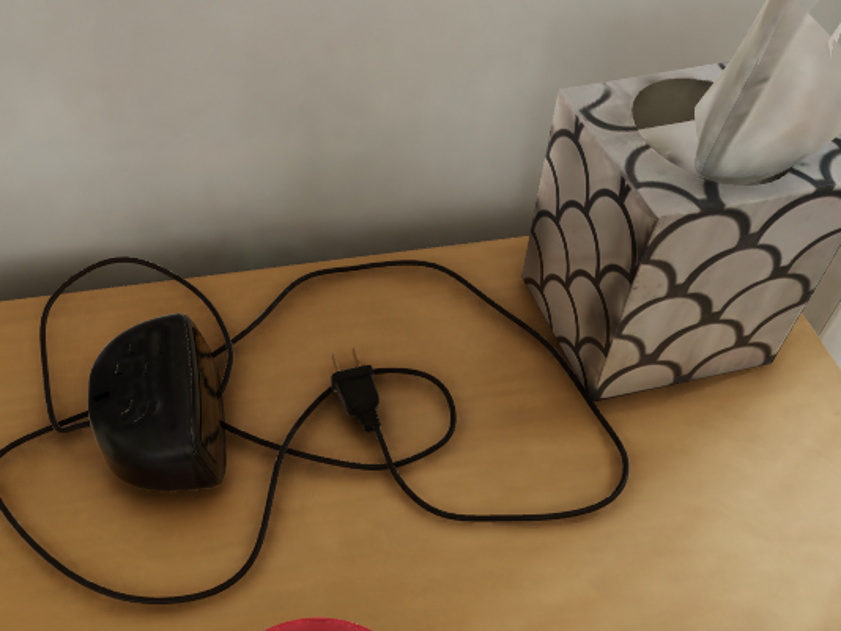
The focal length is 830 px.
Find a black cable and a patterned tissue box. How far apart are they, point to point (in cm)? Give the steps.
Black cable: at (358, 391), depth ≈ 45.8 cm
Patterned tissue box: at (640, 225), depth ≈ 38.0 cm
Offset in the image plane ≈ 14.6 cm
Depth offset = 45.8 - 38.0 = 7.8 cm
Distance = sqrt(offset in the image plane^2 + depth offset^2) = sqrt(14.6^2 + 7.8^2) = 16.6 cm
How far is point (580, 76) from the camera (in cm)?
51.6
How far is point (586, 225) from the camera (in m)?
0.431
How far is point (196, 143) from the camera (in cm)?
52.1
